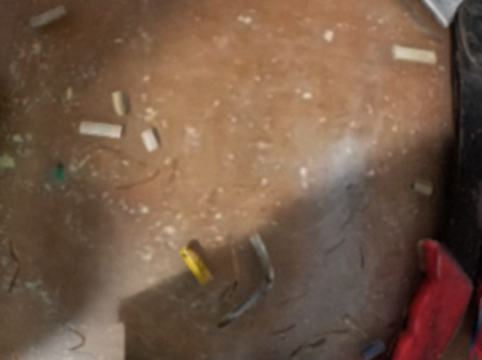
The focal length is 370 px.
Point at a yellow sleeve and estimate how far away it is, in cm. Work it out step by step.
Position in the image: (194, 258)
Endpoints: (184, 247), (208, 283)
Span in the image = sqrt((208 - 184)**2 + (283 - 247)**2) = 43 px
Physical span ~ 1.4 cm
Depth = focal length * physical span / span in the image = 370 * 1.4 / 43 = 12.0 cm
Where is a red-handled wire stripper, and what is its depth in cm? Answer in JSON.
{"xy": [412, 349], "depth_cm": 11.1}
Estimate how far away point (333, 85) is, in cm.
11.1
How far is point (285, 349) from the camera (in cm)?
12.4
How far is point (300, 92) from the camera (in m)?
0.112
